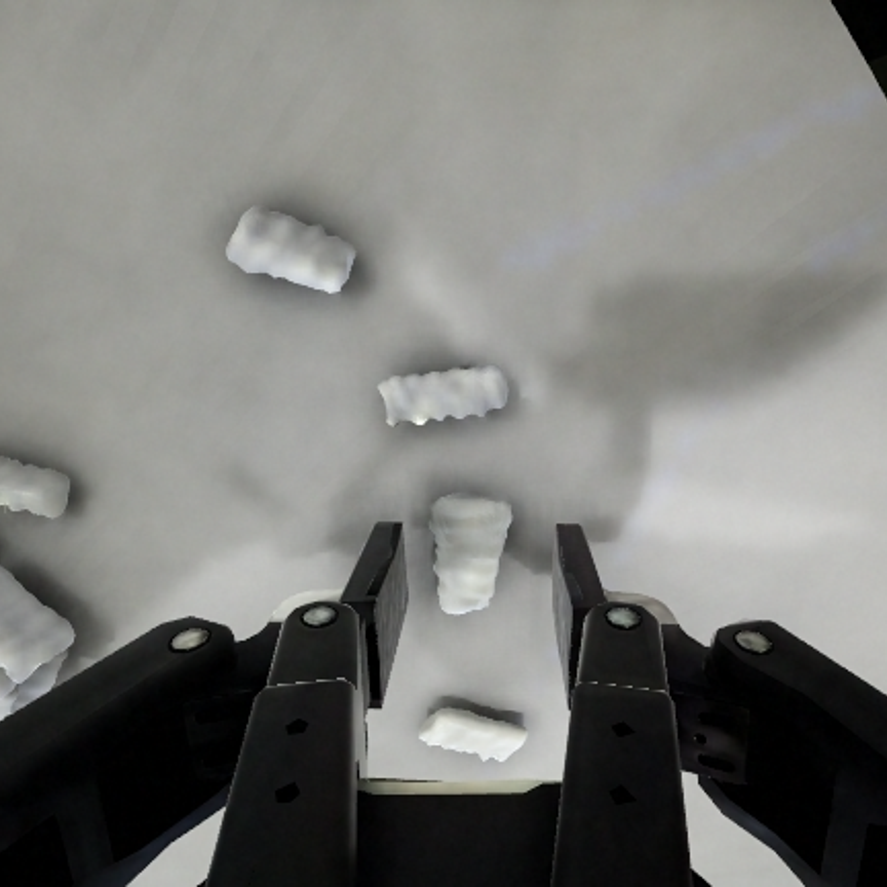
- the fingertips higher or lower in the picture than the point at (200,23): lower
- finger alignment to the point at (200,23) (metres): left 0.053, then up 0.110
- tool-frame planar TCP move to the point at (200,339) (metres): left 0.061, then up 0.049
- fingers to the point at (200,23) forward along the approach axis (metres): 0.007
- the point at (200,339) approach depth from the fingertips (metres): 0.008
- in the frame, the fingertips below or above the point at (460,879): above
